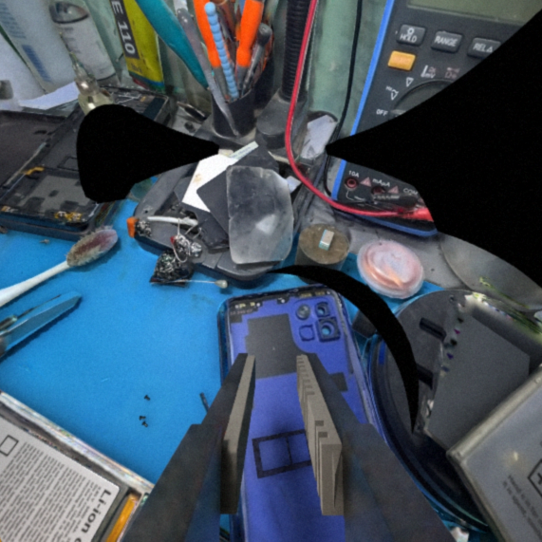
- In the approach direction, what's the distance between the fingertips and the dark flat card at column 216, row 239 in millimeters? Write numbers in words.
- Seventy-one millimetres
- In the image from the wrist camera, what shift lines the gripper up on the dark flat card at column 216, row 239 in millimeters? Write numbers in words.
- Left: thirty-eight millimetres, up: fifty-eight millimetres
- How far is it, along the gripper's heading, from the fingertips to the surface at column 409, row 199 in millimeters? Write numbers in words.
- Seventy-five millimetres
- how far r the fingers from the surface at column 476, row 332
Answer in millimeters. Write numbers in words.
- One hundred eleven millimetres
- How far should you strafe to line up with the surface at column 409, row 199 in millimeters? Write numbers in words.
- Right: ninety-three millimetres
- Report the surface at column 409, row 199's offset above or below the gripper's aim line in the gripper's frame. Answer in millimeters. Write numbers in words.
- Up: eighty-six millimetres
